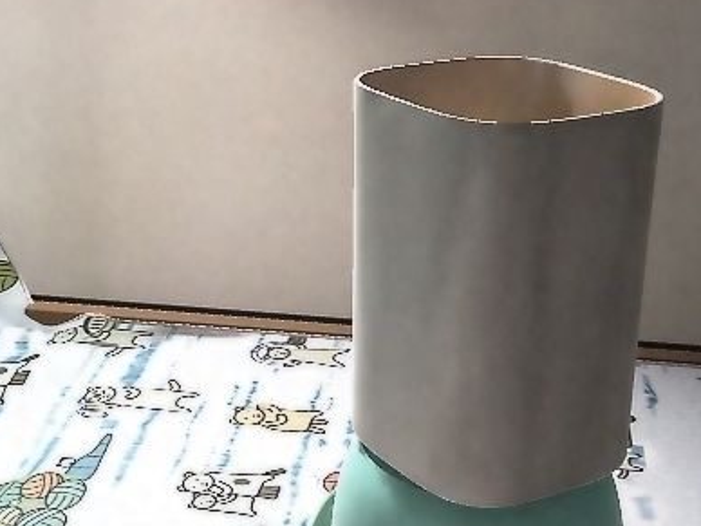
<question>Teleop here, how wide is the beige cup @ (490,252) so I can set the jaws? A rough figure will do.</question>
<answer>8 cm</answer>
<question>Guess the length of the beige cup @ (490,252). A rough figure will do.</question>
<answer>13 cm</answer>
<question>Need depth of the beige cup @ (490,252) from the camera. A rough figure will do.</question>
<answer>36 cm</answer>
